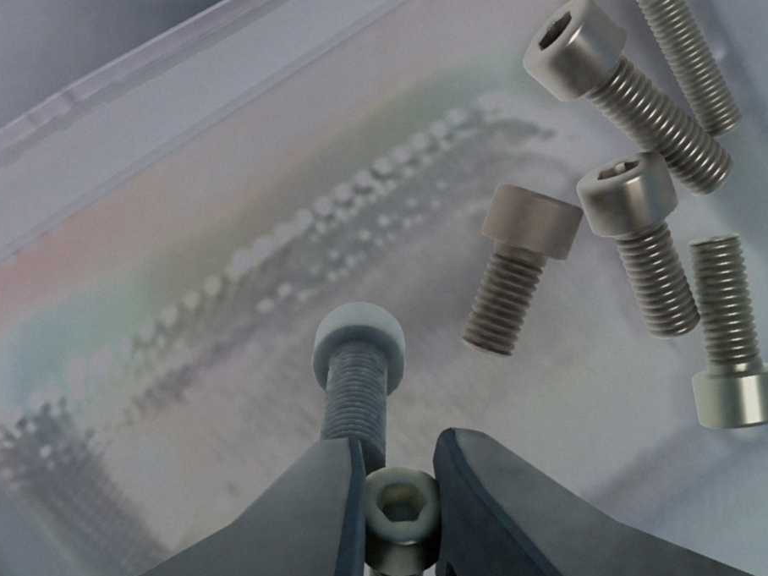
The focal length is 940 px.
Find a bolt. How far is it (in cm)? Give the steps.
Position in the image: (540, 233)
Edge pixels: (485, 353), (542, 194)
Apparent size = sqrt((542 - 485)^2 + (353 - 194)^2) = 169 px
Actual size ≈ 2.4 cm
Distance = focal length * actual size / apparent size = 940 * 2.4 / 169 = 13.3 cm
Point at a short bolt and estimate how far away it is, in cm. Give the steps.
Position in the image: (625, 198)
Edge pixels: (615, 159), (677, 336)
Apparent size = sqrt((677 - 615)^2 + (336 - 159)^2) = 188 px
Actual size ≈ 2.8 cm
Distance = focal length * actual size / apparent size = 940 * 2.8 / 188 = 14.0 cm
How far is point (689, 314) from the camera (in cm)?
14.1
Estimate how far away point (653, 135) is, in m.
0.137
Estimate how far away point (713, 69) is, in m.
0.139
